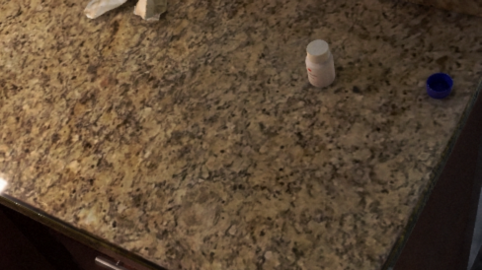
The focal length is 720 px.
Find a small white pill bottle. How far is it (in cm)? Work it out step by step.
Location: (324, 77)
Edges: (307, 72), (333, 68)
Size in pixels = sqrt((333 - 307)^2 + (72 - 68)^2) = 26 px
True size: about 3.2 cm
Distance = focal length * true size / size in pixels = 720 * 3.2 / 26 = 88.6 cm
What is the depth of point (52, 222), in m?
0.92
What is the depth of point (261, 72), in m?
0.96
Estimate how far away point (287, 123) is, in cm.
90.2
